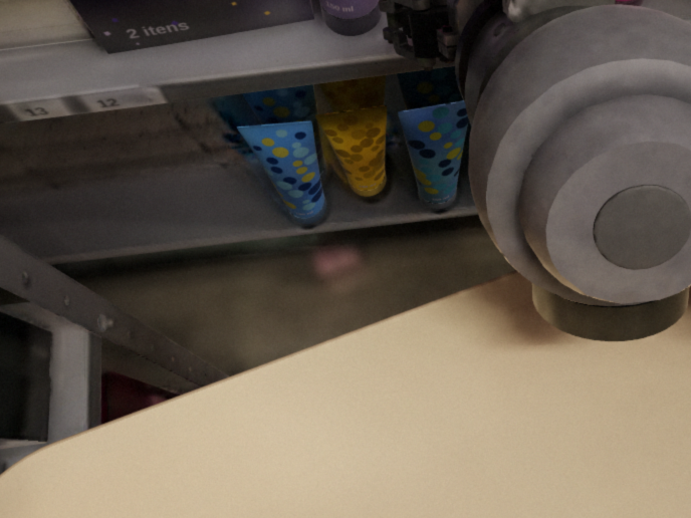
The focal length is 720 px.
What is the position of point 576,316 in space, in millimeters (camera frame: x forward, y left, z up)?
(241, -80, -20)

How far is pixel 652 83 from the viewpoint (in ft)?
0.622

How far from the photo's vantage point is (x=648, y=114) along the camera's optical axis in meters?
0.184

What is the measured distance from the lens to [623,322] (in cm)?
23.4

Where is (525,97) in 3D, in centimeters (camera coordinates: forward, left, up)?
(20.3, -5.2, 4.6)

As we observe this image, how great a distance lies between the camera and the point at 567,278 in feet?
0.675

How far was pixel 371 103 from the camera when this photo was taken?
81.0cm

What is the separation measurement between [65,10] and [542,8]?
1.392ft

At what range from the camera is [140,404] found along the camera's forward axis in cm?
68.0

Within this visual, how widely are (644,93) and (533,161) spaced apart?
35 mm

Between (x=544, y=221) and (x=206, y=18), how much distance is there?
44.2 centimetres

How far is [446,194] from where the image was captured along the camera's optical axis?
859 millimetres

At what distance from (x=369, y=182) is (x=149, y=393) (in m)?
0.352

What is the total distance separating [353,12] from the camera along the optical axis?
1.800 feet
